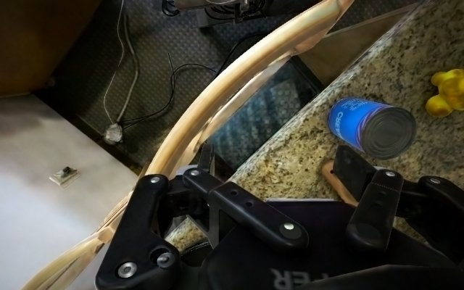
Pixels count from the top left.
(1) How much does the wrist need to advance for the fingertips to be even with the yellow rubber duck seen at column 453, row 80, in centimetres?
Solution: 20.0 centimetres.
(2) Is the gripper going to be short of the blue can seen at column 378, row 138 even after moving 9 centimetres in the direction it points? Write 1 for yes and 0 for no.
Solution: 1
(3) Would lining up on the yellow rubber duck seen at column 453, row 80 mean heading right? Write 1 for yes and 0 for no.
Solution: 1
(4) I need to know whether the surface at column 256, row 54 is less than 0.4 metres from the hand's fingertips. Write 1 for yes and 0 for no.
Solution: 1
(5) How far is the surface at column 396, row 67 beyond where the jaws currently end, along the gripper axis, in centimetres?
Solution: 24.7 centimetres.
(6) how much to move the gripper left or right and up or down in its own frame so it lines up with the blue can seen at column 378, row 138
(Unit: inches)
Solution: Right 6.8 inches, down 1.8 inches.
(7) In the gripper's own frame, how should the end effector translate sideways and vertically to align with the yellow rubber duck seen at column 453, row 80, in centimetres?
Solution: Right 31.4 centimetres, up 2.1 centimetres.
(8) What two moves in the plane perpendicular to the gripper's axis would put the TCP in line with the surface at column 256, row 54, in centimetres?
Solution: Right 0.5 centimetres, up 5.8 centimetres.
